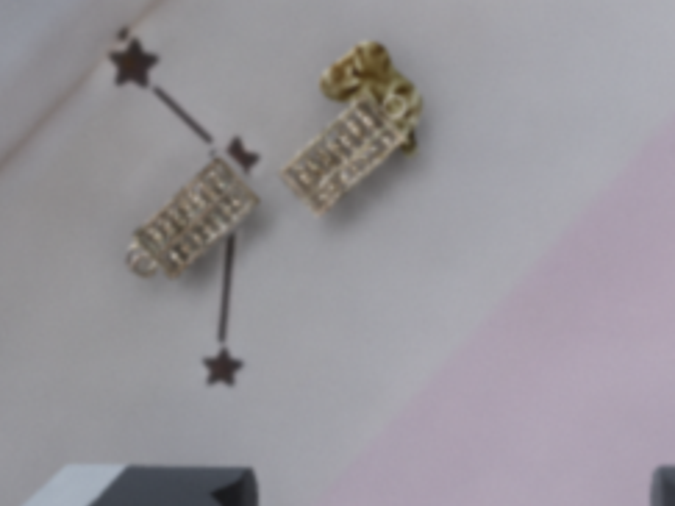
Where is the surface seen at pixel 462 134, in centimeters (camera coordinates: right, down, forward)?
(1.6, -1.5, 12.3)

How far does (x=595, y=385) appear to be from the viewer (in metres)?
0.13

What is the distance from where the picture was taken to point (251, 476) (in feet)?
0.27

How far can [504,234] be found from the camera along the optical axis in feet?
0.41

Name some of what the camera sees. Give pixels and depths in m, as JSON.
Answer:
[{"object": "rectangular grid charm", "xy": [176, 198], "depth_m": 0.128}, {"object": "small charm", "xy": [365, 65], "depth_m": 0.121}]

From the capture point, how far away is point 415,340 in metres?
0.13

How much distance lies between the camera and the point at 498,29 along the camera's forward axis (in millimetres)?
119

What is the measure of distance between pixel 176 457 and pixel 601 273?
6.2 centimetres

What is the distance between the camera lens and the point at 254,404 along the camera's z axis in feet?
0.44

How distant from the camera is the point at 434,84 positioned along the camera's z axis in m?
0.12

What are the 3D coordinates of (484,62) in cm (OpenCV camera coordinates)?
(1.9, -2.4, 12.0)

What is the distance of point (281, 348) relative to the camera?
0.433ft

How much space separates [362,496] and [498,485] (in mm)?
18
